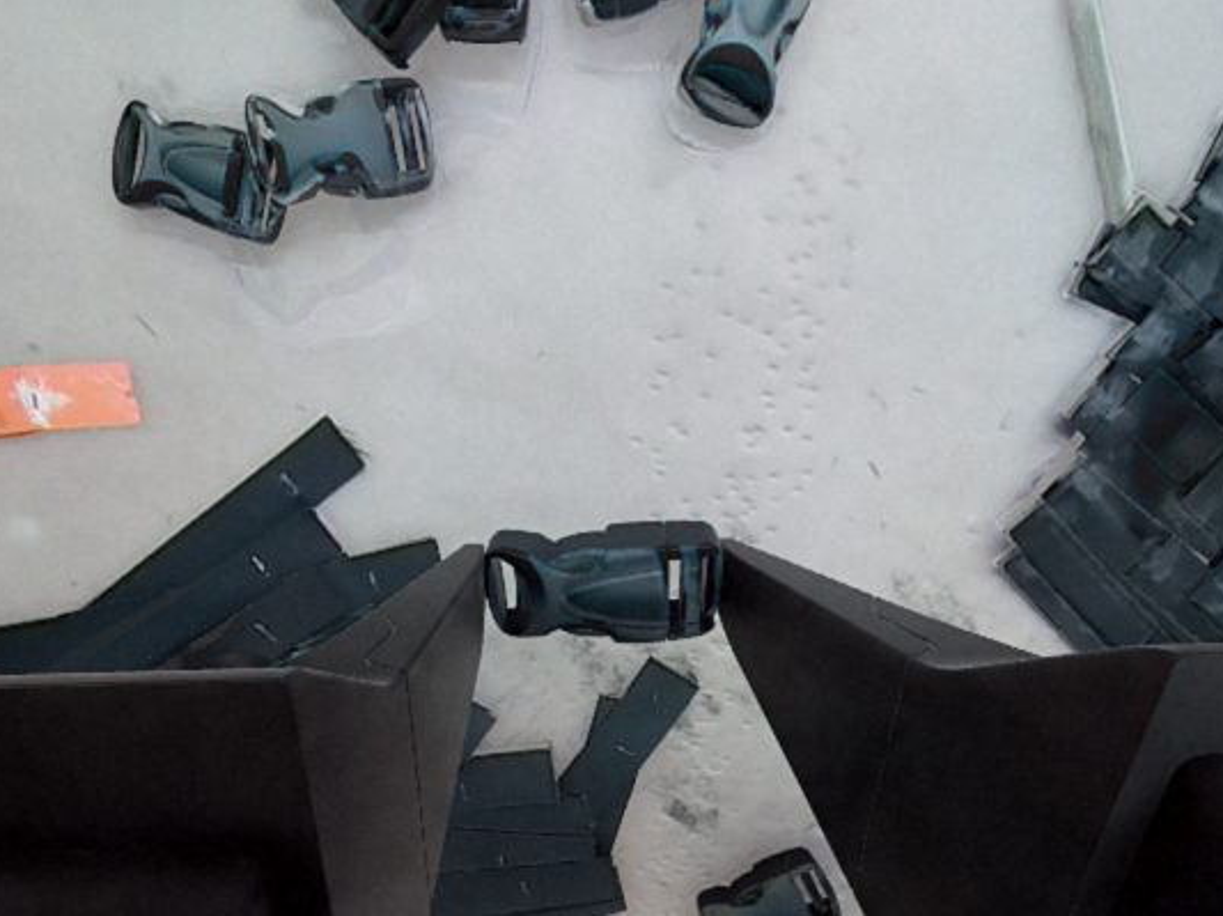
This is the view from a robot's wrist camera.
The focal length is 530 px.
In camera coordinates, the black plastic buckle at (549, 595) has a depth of 10.1 centimeters.
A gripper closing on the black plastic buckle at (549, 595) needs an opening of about 2.1 centimeters.
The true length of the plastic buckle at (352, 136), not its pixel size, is 4.7 centimeters.
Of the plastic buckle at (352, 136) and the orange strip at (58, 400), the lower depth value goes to the plastic buckle.
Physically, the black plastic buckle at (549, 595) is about 4.6 centimeters in length.
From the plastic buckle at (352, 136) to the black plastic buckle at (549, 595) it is 13.1 centimeters.
